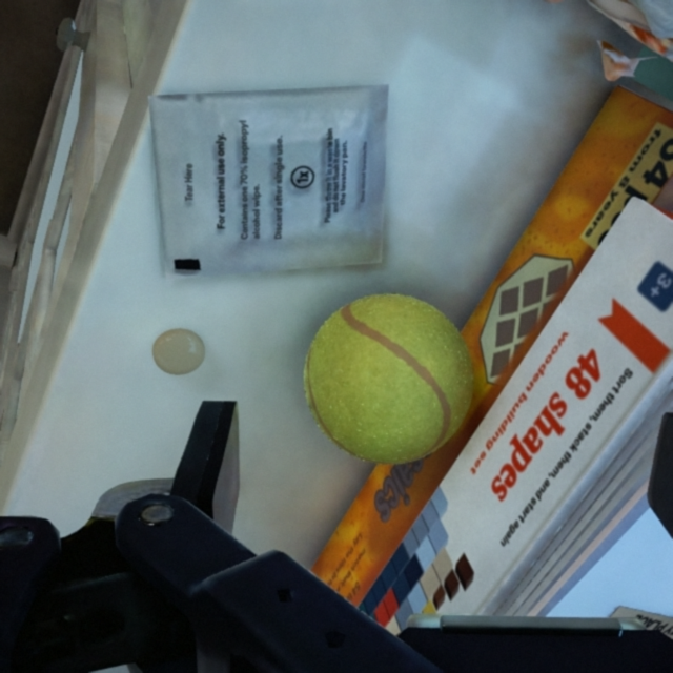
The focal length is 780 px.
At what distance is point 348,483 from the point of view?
36.1cm

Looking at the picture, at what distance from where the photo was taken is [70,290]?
30.9 cm

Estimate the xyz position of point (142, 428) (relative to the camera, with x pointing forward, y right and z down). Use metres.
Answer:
(0.317, -0.078, 0.037)

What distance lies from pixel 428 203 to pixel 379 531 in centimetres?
14.2

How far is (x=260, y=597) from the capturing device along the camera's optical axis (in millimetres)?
90

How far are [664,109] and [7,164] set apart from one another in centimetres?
123.8

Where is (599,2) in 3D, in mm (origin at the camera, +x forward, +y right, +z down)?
(255, 86, -109)

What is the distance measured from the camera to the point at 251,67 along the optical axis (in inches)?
9.92

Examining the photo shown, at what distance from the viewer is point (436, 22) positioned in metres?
0.259

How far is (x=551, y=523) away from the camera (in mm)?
241

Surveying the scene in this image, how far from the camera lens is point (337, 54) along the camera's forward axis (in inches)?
10.09

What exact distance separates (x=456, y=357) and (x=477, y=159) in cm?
7.5

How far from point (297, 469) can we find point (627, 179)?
0.597ft

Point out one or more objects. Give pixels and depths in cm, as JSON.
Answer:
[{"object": "glossy beige disc", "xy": [172, 345], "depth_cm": 29.0}, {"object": "small flat packet", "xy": [328, 208], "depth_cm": 28.1}, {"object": "yellow tennis ball", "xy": [376, 374], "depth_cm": 26.2}]

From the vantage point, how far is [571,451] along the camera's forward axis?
0.240 metres

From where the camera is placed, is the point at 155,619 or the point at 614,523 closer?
the point at 155,619
